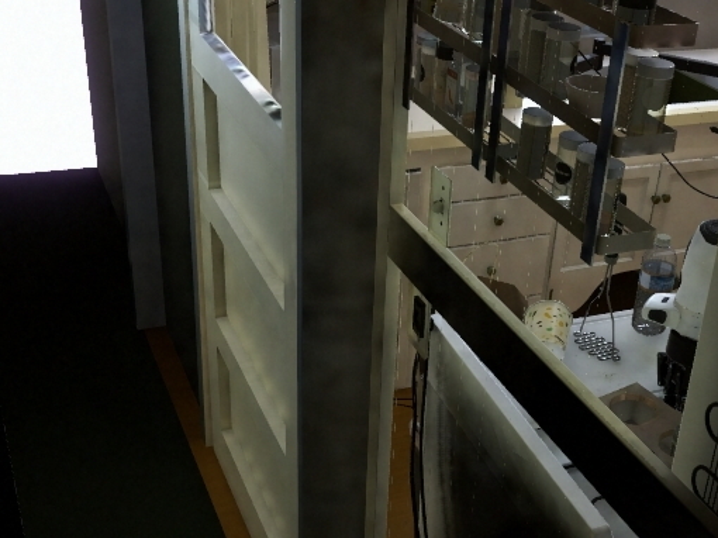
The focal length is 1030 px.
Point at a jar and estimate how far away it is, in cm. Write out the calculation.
Position in the image: (646, 103)
Edge pixels: (644, 135), (656, 57)
Span in the image = sqrt((656 - 644)^2 + (135 - 57)^2) = 79 px
Real span: about 8.7 cm
Depth = focal length * real span / span in the image = 1030 * 8.7 / 79 = 113.4 cm
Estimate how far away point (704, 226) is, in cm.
158.8
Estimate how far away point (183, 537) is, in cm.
284.3
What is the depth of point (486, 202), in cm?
321.0
